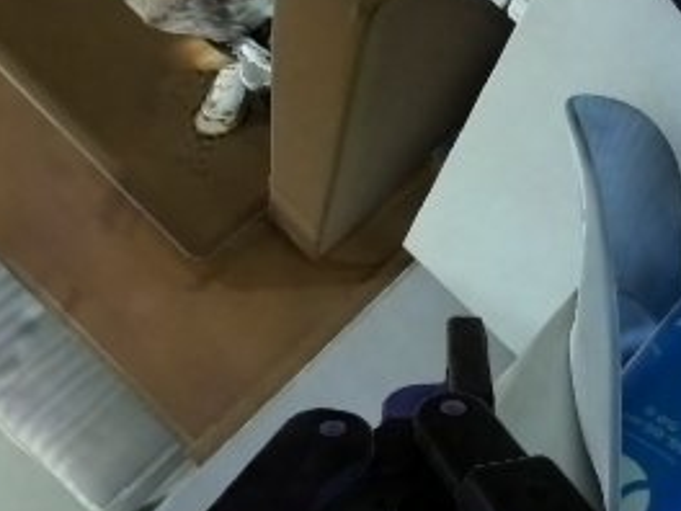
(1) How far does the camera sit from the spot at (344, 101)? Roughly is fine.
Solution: Close to 75 centimeters.
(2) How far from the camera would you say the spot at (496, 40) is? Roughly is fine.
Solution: Depth: 101 centimeters.
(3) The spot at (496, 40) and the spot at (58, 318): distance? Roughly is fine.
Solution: About 74 centimeters.
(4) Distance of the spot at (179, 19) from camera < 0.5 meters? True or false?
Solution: False
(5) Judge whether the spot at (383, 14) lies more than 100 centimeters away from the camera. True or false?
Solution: False
